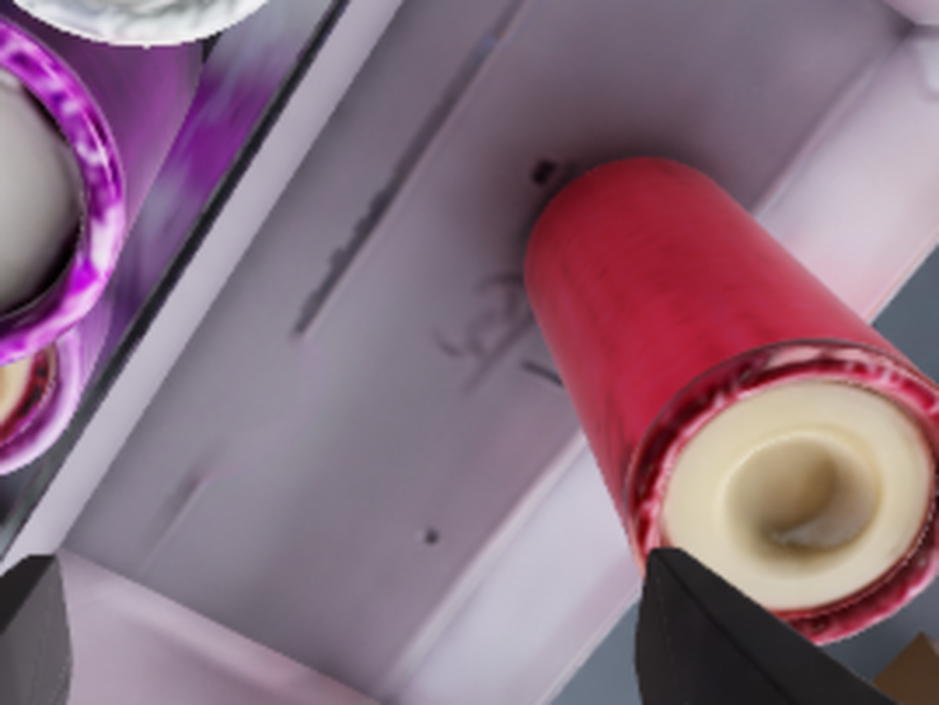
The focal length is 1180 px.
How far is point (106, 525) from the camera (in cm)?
29.8
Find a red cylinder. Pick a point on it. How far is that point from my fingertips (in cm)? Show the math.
Where the fingertips would meet: at (355, 601), depth ≈ 11.3 cm
Red cylinder: at (661, 333), depth ≈ 18.9 cm
Ahead = object depth - fingertip depth = 18.9 - 11.3 = 7.6 cm
Right of the fingertips ≈ 4.9 cm
Down from the fingertips ≈ -2.2 cm
Distance = √(ahead² + right² + down²) = √(7.6² + 4.9² + (-2.2)²) = 9.3 cm
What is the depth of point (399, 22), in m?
0.25
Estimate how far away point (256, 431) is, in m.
0.29
